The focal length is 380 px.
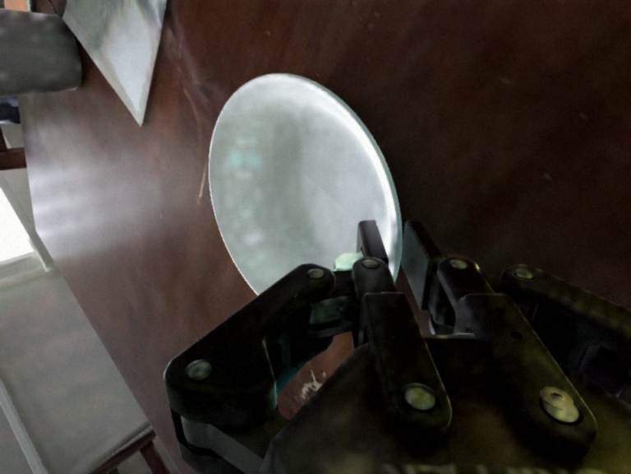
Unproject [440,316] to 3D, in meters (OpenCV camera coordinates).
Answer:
(0.042, 0.027, 0.130)

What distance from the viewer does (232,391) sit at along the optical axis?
0.08 metres

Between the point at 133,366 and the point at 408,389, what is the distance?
673 millimetres

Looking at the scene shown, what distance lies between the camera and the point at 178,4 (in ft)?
0.85

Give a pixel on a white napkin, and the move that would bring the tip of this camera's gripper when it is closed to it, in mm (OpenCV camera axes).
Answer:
(95, 24), offset (-226, -189, 168)

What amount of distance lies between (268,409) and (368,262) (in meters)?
0.06

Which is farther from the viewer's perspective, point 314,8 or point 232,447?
point 314,8

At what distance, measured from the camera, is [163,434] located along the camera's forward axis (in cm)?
64.4

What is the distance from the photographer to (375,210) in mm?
199

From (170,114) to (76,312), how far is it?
1258mm

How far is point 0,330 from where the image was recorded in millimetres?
1178

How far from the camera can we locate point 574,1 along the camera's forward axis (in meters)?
0.12

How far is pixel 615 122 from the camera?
127 millimetres

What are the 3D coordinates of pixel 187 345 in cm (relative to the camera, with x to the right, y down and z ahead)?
(-14.8, 12.5, 44.4)

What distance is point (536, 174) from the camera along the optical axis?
0.484ft

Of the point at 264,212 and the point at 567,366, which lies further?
the point at 264,212

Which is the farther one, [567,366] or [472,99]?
[472,99]
